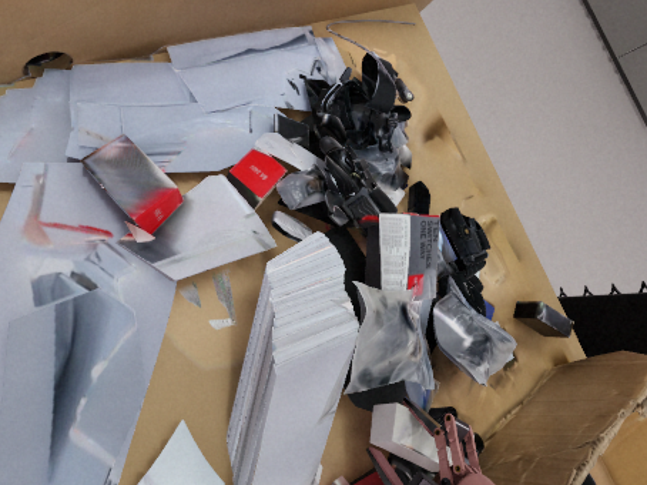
In this photo, of the spot at (223, 240) and the grey mailer bag @ (69, 380), the one closer to the camera is the grey mailer bag @ (69, 380).
Measured point to point, the spot at (177, 210) and the grey mailer bag @ (69, 380) are 198 mm apart.
Comparing the open grey red carton @ (404, 260) with the spot at (402, 59), the object at greater depth is the spot at (402, 59).
From the open grey red carton @ (404, 260) to the spot at (103, 127) it is 367 mm.
Looking through the camera, the spot at (177, 210) is about 442 mm away.
From where the picture was taken, the spot at (103, 127) is about 433 mm away.
The distance of the spot at (90, 337) from the spot at (205, 331) is about 147 mm.
